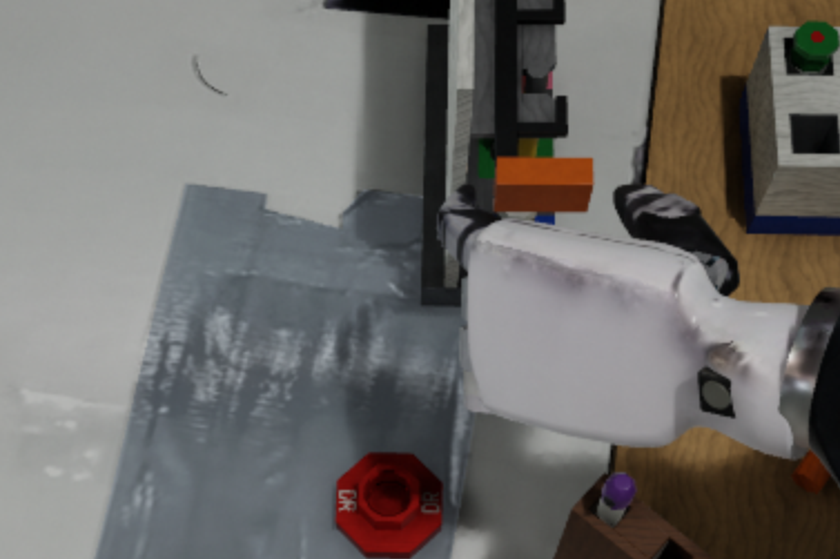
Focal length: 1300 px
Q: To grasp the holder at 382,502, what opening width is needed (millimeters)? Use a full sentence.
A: The holder at 382,502 is approximately 56 mm in width.
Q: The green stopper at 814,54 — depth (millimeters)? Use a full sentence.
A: The green stopper at 814,54 is at a depth of 686 mm.
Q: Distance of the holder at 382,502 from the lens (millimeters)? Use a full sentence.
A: The estimated depth of the holder at 382,502 from the camera is 696 mm.
